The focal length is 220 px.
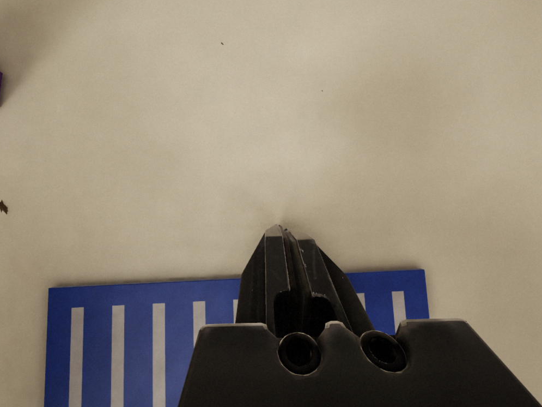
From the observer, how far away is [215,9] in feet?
0.414

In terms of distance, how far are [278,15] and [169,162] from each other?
0.345 feet

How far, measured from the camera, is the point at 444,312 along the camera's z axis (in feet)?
0.376

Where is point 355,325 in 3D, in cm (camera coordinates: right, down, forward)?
(2.0, 2.9, 5.3)

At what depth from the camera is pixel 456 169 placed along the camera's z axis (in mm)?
121

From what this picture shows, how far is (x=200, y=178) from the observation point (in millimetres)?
119

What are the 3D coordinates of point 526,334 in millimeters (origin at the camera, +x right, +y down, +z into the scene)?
(131, 67, 114)

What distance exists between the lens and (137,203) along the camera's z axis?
117 millimetres

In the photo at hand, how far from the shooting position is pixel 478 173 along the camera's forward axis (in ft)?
0.395

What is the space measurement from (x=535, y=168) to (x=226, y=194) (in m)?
0.170

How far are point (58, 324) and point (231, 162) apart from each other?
117 mm

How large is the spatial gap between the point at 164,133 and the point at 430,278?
0.162m

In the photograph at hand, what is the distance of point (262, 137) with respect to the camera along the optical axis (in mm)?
121

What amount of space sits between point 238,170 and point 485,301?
0.480 ft

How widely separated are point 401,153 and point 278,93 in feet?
0.248

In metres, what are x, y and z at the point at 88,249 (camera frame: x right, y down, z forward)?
(-0.096, 0.024, 0.115)

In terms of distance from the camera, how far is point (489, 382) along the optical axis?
0.023 m

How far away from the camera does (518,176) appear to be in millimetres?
121
